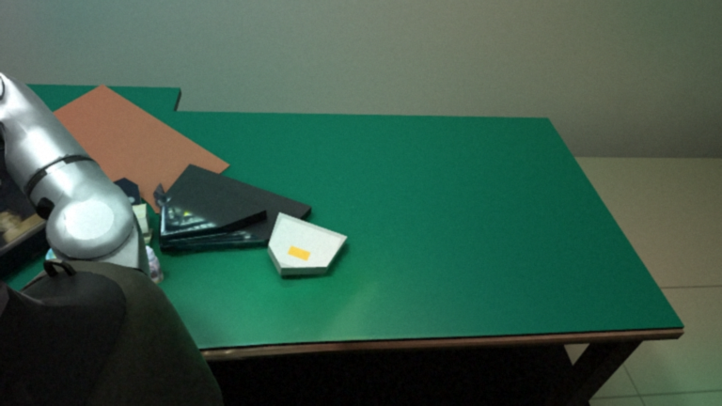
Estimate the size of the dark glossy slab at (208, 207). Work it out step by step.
Real size ≈ 14.0 cm
Endpoints: (161, 216), (247, 201)
Size in the image = √((247 − 161)² + (216 − 201)²) = 87 px
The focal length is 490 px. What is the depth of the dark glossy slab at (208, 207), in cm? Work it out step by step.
Distance = focal length × real size ÷ size in the image = 490 × 14.0 ÷ 87 = 78.9 cm
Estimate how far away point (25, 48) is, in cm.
177.8
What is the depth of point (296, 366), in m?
1.49
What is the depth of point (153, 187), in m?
0.92
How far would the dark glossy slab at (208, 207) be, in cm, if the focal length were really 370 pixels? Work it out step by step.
Distance = focal length × real size ÷ size in the image = 370 × 14.0 ÷ 87 = 59.5 cm
